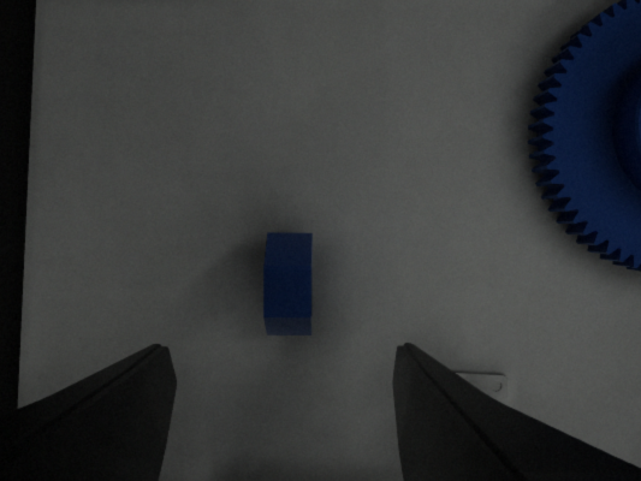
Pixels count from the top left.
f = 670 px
[INFO] foreground pick, the blue block near (295, 283) vs the spot at pixel (627, 439): The blue block near (295, 283).
[INFO] foreground pick, the spot at pixel (421, 357) vs the spot at pixel (356, 118): The spot at pixel (421, 357).
[INFO] foreground pick, the spot at pixel (581, 131) vs the spot at pixel (491, 408): The spot at pixel (491, 408).
[INFO] estimated 3D distance, the spot at pixel (356, 118) to the spot at pixel (581, 131): 4.8 centimeters.
[INFO] estimated depth of the spot at pixel (165, 319): 15.1 centimeters.
